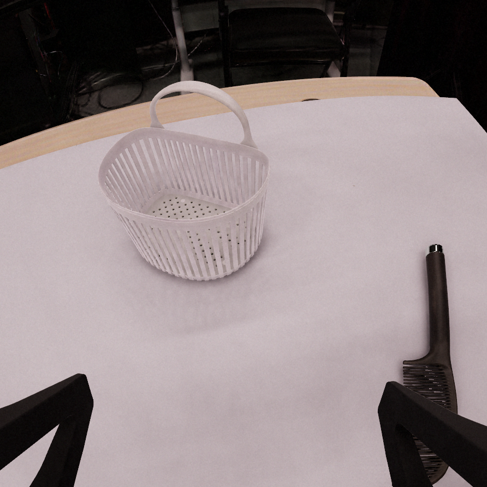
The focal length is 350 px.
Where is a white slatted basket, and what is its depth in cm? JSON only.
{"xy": [176, 237], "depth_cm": 24.3}
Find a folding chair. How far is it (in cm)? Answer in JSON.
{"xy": [250, 39], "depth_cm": 98.4}
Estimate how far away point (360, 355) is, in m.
0.269
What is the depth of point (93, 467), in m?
0.228
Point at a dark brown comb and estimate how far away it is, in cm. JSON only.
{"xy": [437, 299], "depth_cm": 26.8}
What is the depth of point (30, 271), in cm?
32.2
